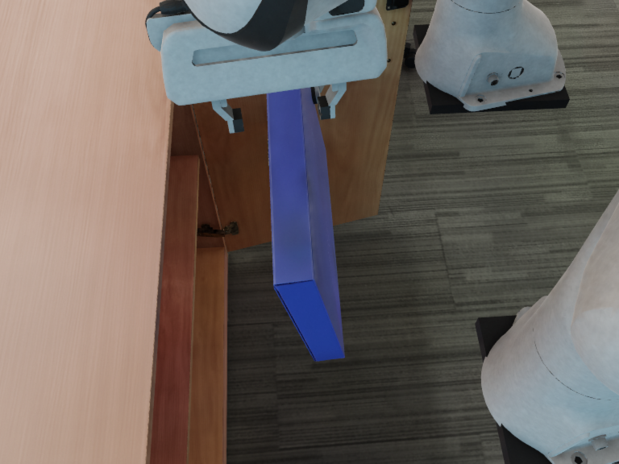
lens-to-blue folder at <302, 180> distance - 62 centimeters
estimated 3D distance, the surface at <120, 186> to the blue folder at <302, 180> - 33 centimeters
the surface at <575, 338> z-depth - 38 centimeters
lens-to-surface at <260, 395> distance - 160 centimeters
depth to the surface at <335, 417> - 156 centimeters
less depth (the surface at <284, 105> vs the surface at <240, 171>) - the surface at <284, 105>
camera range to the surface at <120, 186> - 85 centimeters
